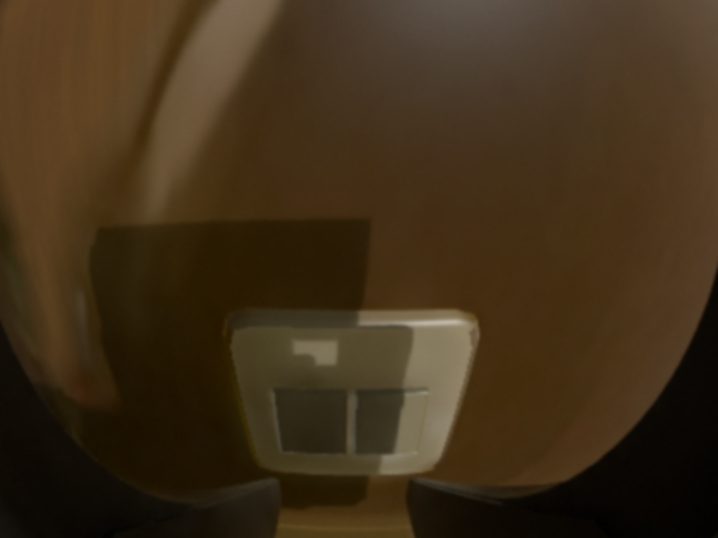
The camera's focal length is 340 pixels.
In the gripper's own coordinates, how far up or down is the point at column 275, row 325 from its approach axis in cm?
Up 5.6 centimetres

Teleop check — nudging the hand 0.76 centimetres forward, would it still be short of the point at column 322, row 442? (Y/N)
Y

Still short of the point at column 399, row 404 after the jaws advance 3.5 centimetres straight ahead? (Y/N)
N

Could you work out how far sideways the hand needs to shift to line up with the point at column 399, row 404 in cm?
Right 1.9 centimetres

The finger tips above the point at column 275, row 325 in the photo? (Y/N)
N

